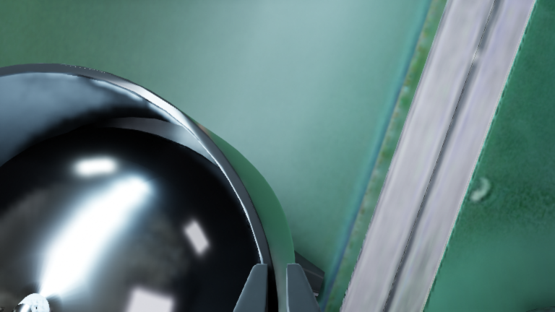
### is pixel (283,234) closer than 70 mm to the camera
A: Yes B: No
B

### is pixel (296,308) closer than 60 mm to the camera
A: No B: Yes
A

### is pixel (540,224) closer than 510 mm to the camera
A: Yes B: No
A

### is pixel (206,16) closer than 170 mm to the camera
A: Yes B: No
B

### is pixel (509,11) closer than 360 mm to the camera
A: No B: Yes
B

